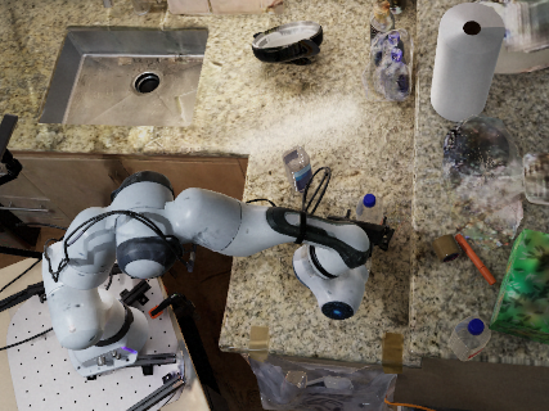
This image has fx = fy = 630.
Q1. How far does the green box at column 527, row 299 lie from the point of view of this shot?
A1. 136 centimetres

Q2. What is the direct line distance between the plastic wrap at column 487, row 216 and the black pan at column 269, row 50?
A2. 77 centimetres

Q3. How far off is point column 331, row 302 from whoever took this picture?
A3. 134 centimetres

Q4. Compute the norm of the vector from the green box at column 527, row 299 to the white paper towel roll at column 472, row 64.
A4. 54 centimetres

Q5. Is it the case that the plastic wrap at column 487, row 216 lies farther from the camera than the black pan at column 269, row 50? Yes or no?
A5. no

